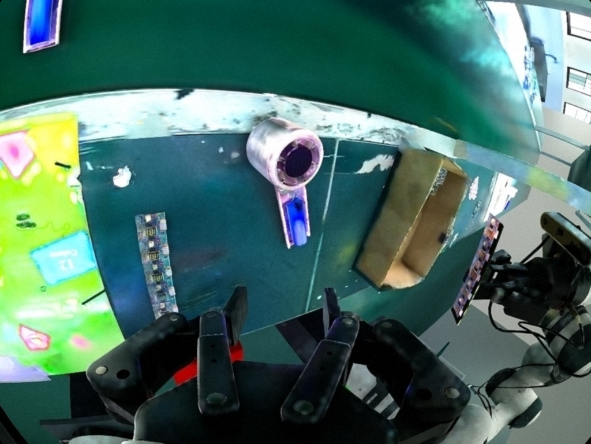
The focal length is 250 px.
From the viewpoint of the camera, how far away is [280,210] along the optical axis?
275 millimetres

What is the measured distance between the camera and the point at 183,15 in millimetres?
157

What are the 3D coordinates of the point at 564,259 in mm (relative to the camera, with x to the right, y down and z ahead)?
(386, 54, 214)

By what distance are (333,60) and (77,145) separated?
11.18 inches

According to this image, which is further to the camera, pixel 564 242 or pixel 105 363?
pixel 564 242

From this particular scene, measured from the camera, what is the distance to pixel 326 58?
0.252 metres

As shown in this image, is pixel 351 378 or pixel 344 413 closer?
pixel 344 413

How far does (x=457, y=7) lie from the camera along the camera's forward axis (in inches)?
12.95

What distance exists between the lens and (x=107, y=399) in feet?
0.195

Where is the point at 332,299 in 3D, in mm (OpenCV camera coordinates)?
(21, 43, 137)

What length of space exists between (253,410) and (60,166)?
23.2 centimetres

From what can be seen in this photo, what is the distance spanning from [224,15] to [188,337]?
25.8 centimetres

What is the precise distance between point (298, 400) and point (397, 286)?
0.428 meters

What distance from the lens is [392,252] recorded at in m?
0.377

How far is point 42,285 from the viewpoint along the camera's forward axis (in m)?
0.165

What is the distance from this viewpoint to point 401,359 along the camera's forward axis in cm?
8.4

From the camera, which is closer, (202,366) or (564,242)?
(202,366)
